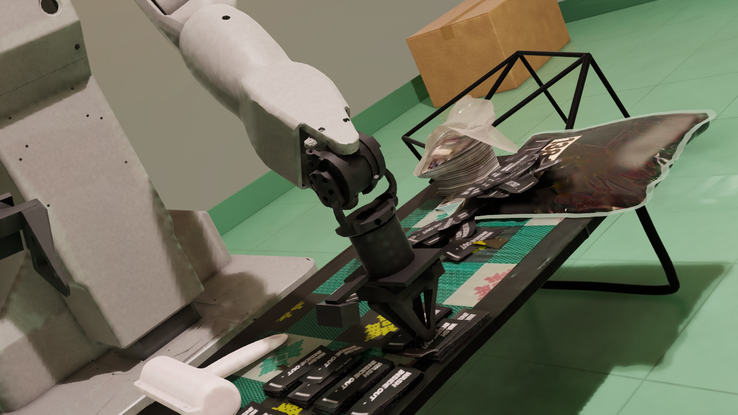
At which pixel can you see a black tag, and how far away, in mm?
(428, 233), 1179 mm

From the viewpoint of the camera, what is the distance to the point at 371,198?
2.388 m

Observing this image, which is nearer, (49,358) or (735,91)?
(49,358)

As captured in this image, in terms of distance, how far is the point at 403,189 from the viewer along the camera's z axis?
2.336 meters

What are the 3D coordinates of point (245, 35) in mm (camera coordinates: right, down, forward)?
(-145, -203, 937)

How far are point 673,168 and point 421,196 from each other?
2.063 ft

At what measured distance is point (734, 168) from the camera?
156.5 cm

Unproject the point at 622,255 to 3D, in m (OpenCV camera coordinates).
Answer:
(0.460, 0.086, 1.438)

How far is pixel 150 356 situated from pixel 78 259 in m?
0.200

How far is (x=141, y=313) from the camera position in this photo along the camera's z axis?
124.5 cm

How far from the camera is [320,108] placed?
0.839 metres

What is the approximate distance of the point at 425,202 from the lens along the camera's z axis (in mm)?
1358

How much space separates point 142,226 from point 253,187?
1.553m

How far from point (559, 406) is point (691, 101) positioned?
1.166 m

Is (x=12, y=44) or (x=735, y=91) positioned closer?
(x=12, y=44)

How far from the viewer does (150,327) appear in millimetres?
1254

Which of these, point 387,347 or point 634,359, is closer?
point 387,347

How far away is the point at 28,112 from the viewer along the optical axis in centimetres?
114.6
